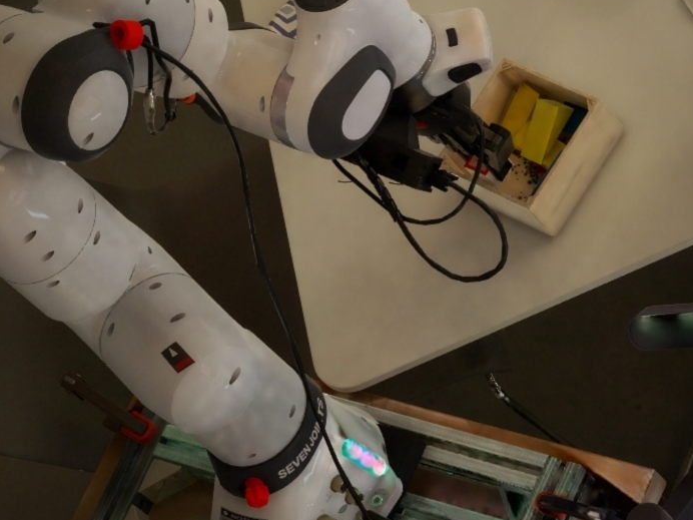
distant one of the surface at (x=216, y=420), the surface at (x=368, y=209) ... the surface at (x=368, y=209)
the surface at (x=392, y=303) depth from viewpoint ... 3.5 m
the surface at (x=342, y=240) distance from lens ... 3.6 m
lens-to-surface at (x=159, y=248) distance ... 3.1 m
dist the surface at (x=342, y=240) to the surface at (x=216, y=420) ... 0.5 m
